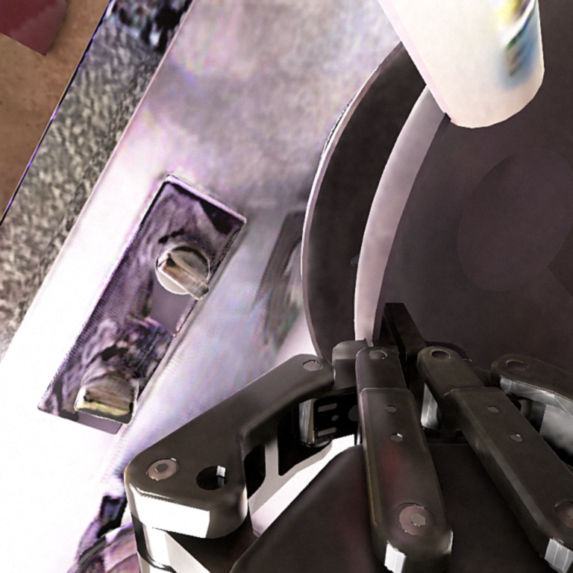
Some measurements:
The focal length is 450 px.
Operator: Give me the range from the camera to the spot at (502,221).
Robot: 26.6cm
Operator: how far is it the spot at (100,275) to the spot at (395,237)
Robot: 26.3cm
Operator: Give me the depth of the spot at (459,310).
Robot: 28.0cm
Operator: How far is the spot at (289,556) from where the picture was taken?
Robot: 7.0cm
Operator: What is the distance between the spot at (459,310) and the spot at (502,221), measured point to point?
Robot: 5.9cm
